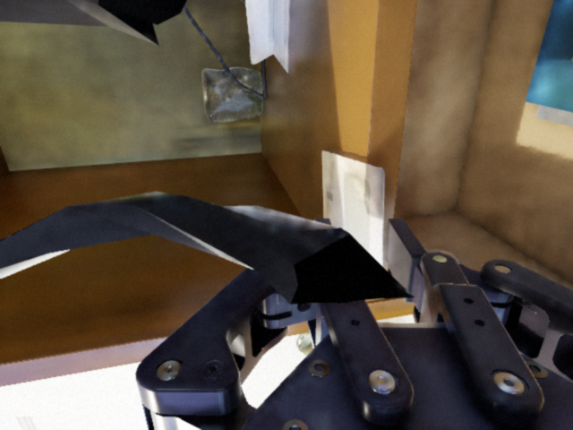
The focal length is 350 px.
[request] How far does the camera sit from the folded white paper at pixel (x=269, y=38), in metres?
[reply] Around 0.353m.
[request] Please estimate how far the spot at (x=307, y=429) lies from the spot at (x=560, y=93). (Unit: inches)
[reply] It's about 8.6in.
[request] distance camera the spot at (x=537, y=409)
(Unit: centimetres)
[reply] About 6.7cm.
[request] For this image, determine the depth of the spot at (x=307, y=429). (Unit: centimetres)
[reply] I'd estimate 6.9cm.
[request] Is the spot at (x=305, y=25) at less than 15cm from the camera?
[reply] No
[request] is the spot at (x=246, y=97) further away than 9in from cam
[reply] Yes
